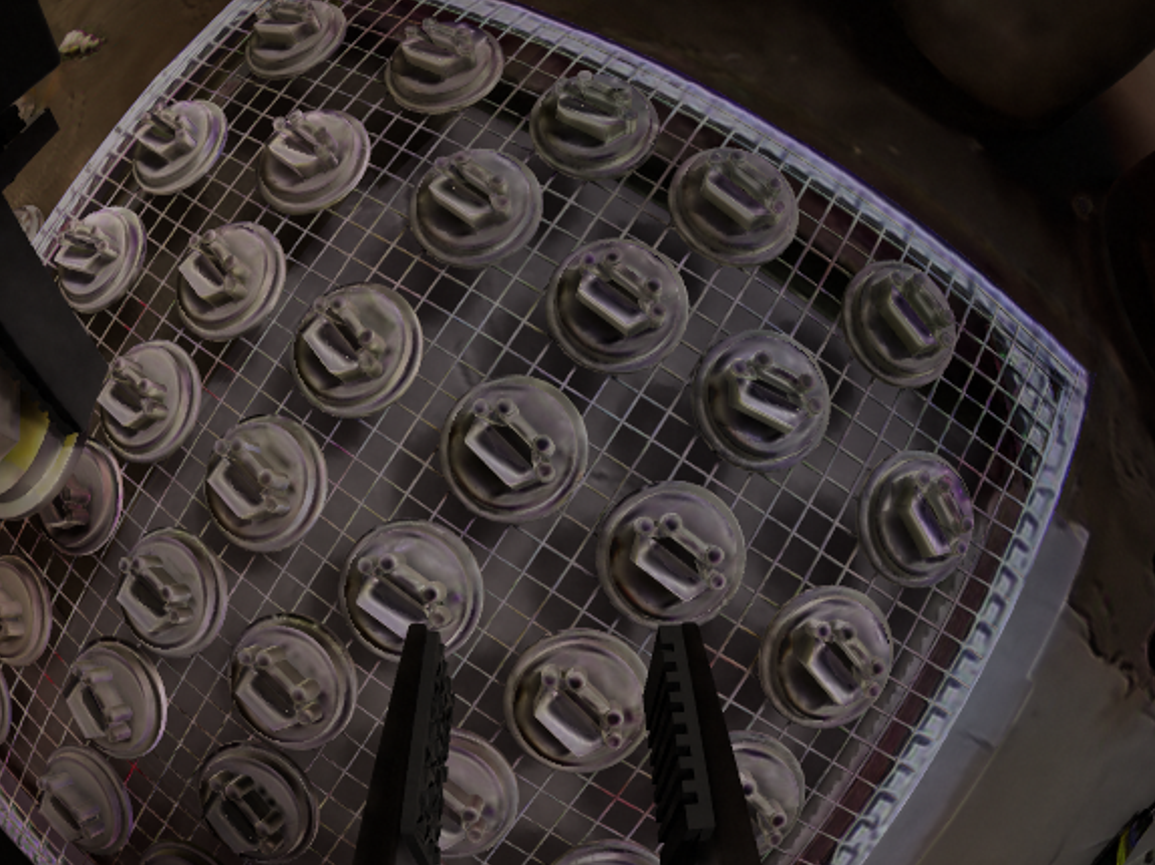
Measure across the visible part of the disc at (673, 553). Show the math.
Physical size ≈ 6.7 cm
Edges: (595, 564), (744, 544)
Size in pixels = √((744 − 595)² + (564 − 544)²) = 150 px
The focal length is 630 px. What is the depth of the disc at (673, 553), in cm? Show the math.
Distance from the camera = focal length × physical size / size in pixels = 630 × 6.7 / 150 = 28.1 cm
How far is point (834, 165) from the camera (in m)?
0.288
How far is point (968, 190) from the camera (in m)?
0.354
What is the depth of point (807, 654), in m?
0.242
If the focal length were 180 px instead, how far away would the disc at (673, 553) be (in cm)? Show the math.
Distance from the camera = focal length × physical size / size in pixels = 180 × 6.7 / 150 = 8.0 cm
